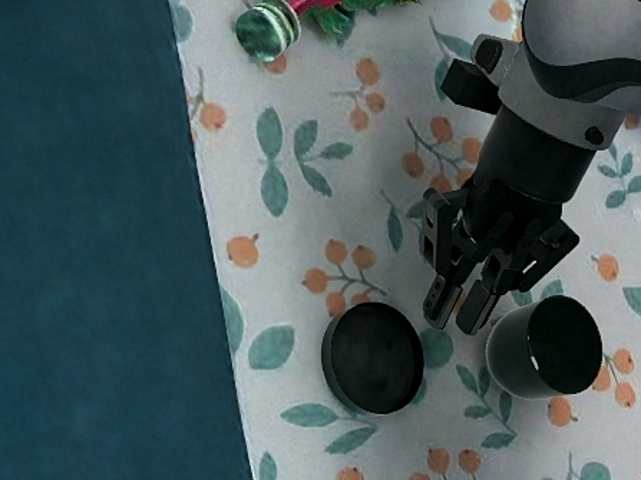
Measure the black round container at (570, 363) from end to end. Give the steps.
Real size ≈ 9.0 cm
Edges: (489, 369), (599, 333)
Size in the image = √((599 − 489)² + (369 − 333)²) = 116 px
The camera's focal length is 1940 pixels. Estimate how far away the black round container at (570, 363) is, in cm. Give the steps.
Depth = focal length × real size ÷ size in the image = 1940 × 9.0 ÷ 116 = 150.5 cm
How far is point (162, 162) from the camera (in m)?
1.366
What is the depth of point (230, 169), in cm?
139.8
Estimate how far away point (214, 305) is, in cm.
137.2
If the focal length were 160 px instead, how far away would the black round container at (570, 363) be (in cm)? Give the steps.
Depth = focal length × real size ÷ size in the image = 160 × 9.0 ÷ 116 = 12.4 cm
